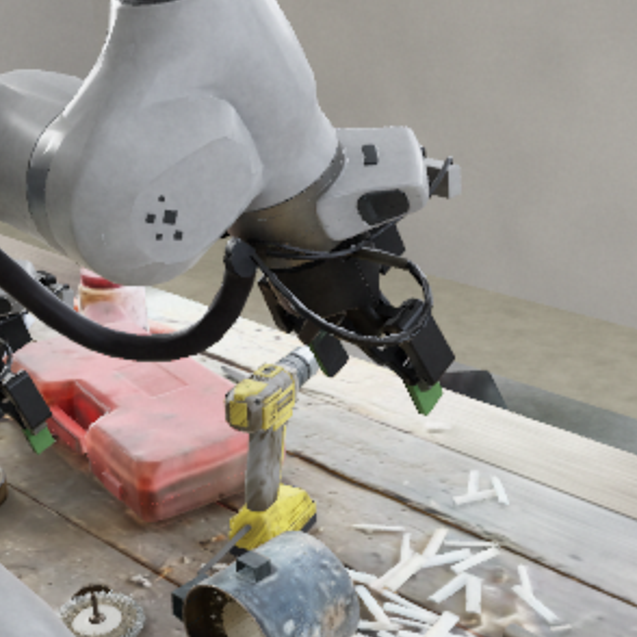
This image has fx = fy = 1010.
Q: What's the distance from my viewpoint to the round grey wire brush wheel at column 94, row 620 in mm? Reply in plain English.
A: The distance from the camera to the round grey wire brush wheel at column 94, row 620 is 1097mm.
Q: checking depth order, the yellow cordless drill at column 269, row 508 or the dark metal motor housing at column 289, row 583 nearer the camera? Reply in plain English.
A: Of the yellow cordless drill at column 269, row 508 and the dark metal motor housing at column 289, row 583, the lower depth value goes to the dark metal motor housing.
Q: How far from the camera would you say pixel column 215, row 102 is in mm? Reply in plain English.
A: From the lens, pixel column 215, row 102 is about 543mm away.
Q: please estimate depth for pixel column 317, row 609
In mm, please. Reply in plain English.
A: Pixel column 317, row 609 is at a depth of 970mm.
